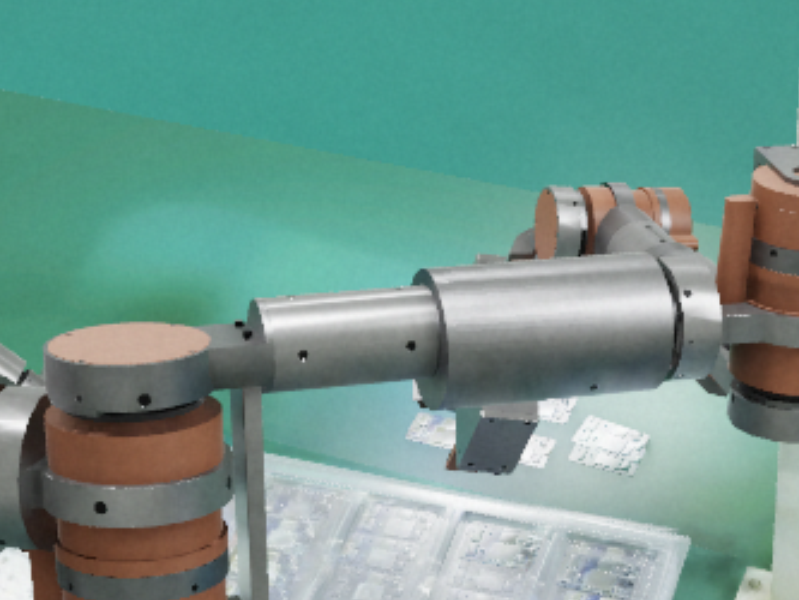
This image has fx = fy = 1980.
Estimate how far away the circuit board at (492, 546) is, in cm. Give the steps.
Actual span ≈ 6.1 cm
Opposite edges: (463, 541), (536, 554)
Span in the image = √((536 − 463)² + (554 − 541)²) = 74 px
Depth = focal length × actual span / span in the image = 1980 × 6.1 / 74 = 163.2 cm
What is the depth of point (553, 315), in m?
0.997
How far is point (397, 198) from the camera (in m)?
1.989
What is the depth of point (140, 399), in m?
0.941
